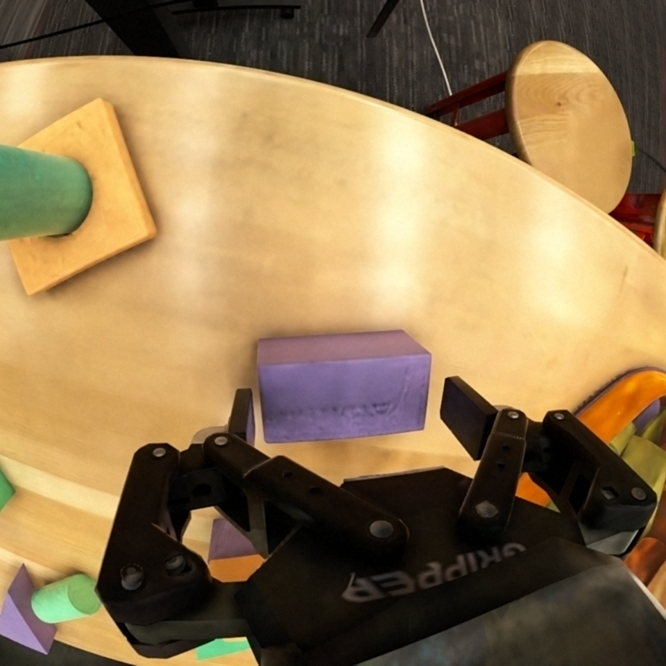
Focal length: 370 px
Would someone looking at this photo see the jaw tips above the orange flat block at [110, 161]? no
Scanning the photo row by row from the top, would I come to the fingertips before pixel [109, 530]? yes
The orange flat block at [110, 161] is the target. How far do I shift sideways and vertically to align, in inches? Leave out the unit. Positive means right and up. [-4.2, +4.2]
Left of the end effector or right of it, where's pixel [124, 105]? left
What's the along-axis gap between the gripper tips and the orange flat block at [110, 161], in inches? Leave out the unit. 0.3
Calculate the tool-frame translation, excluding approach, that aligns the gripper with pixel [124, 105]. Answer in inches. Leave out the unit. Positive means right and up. [-4.2, +5.5]
